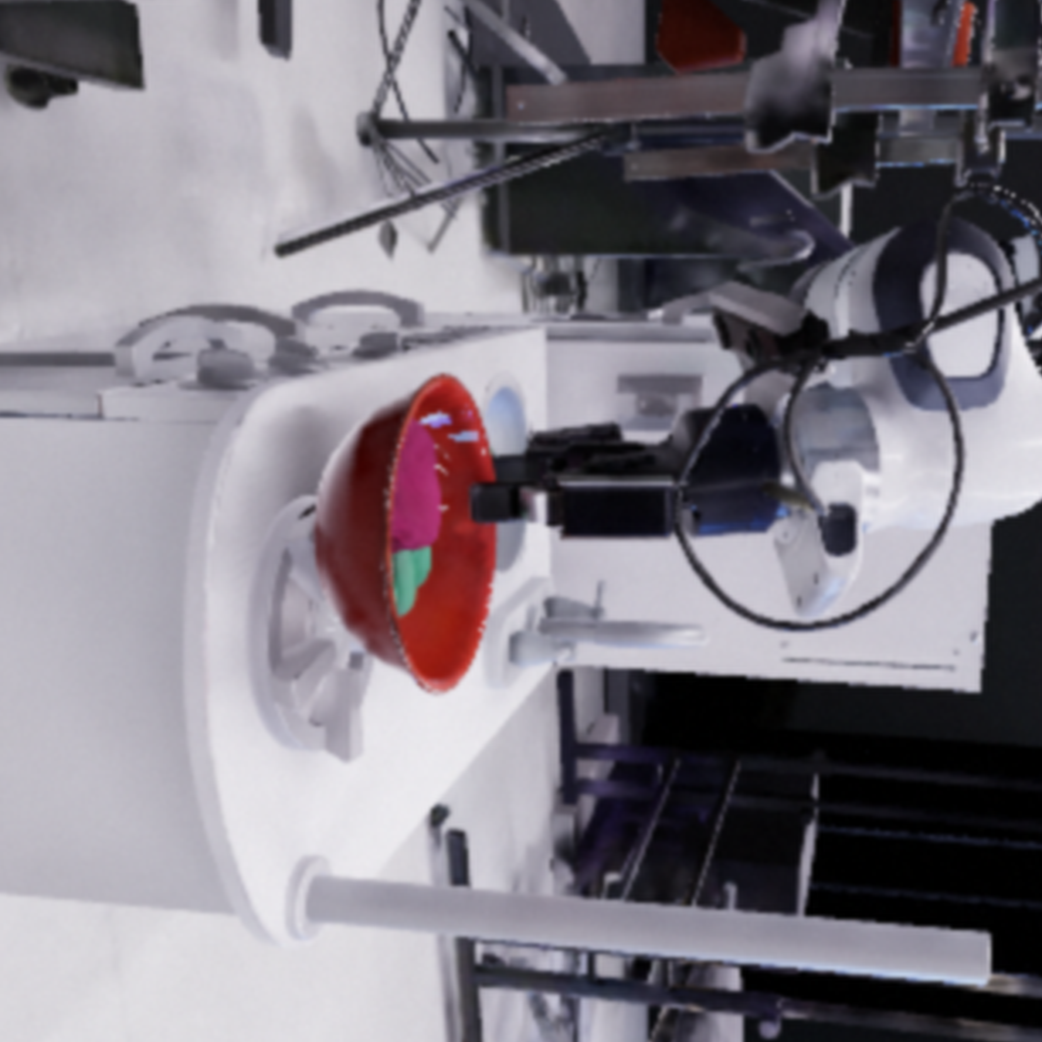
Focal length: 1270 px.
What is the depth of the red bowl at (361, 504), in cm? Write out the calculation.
Actual span ≈ 13.1 cm
Edges: (403, 394), (403, 674)
Span in the image = 674 − 394 = 280 px
Depth = focal length × actual span / span in the image = 1270 × 13.1 / 280 = 59.4 cm
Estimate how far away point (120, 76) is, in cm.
105.7
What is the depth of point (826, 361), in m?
0.618
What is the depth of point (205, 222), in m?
1.340
